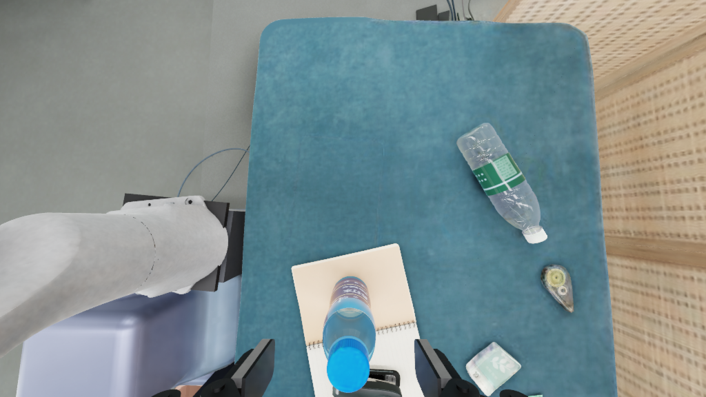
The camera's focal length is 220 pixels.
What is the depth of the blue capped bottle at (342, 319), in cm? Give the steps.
True size ≈ 6.0 cm
Endpoints: (325, 319), (373, 319)
Size in the image = 373 - 325 = 48 px
Depth = focal length · true size / size in the image = 220 · 6.0 / 48 = 27.5 cm
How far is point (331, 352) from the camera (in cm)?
21.2
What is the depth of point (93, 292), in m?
0.223
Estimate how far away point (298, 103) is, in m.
0.452
